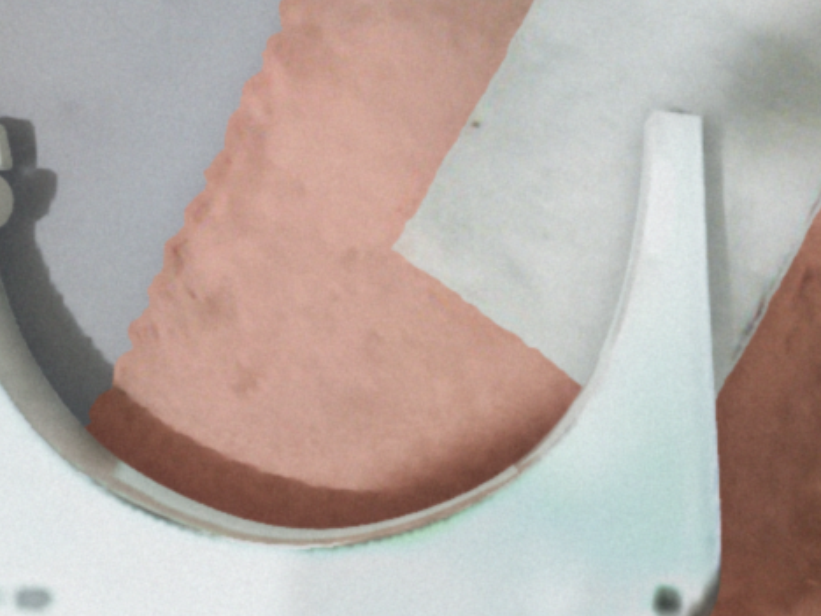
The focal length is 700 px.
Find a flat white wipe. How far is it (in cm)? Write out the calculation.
Location: (534, 186)
Opposite edges: (510, 39), (817, 213)
Apparent span = sqrt((817 - 510)**2 + (213 - 39)**2) = 353 px
Physical span ~ 9.3 cm
Distance from the camera = focal length * physical span / apparent span = 700 * 9.3 / 353 = 18.4 cm
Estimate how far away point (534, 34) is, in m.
0.183
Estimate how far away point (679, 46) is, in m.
0.183
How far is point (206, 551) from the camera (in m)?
0.165
